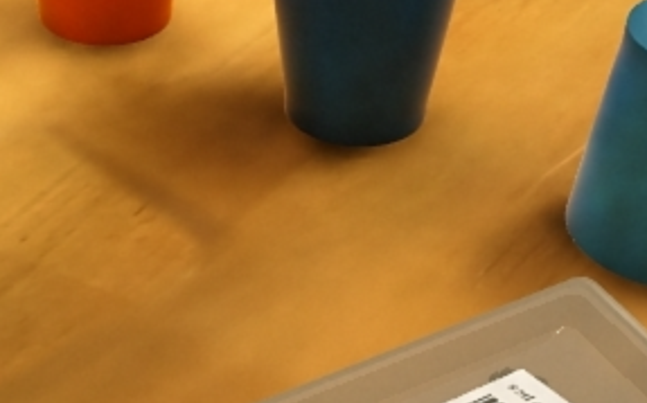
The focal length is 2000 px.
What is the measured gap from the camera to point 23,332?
0.674 m

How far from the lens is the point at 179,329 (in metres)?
0.680

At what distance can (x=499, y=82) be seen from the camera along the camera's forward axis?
2.718ft

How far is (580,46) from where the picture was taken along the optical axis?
85.7 centimetres

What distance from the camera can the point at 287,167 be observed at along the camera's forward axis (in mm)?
767

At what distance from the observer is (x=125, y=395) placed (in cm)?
65.0

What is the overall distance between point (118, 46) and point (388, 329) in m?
0.214

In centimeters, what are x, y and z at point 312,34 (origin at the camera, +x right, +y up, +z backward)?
(-0.4, 6.2, -75.0)

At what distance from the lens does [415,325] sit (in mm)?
690

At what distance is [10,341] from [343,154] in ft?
0.557

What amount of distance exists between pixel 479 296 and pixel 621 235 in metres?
0.054

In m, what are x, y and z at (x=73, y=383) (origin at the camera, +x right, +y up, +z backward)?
(-0.082, -0.060, -0.653)

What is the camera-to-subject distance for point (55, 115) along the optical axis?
78.8 centimetres

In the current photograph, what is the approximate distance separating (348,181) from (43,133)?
0.121m
